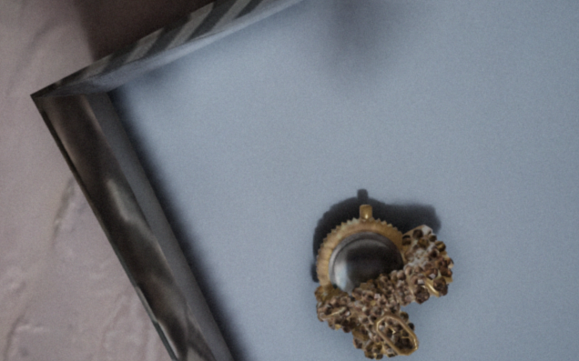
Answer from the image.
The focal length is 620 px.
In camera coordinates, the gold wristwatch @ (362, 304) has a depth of 0.161m.
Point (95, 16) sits 0.167m from the camera.
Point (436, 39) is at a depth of 0.165m.
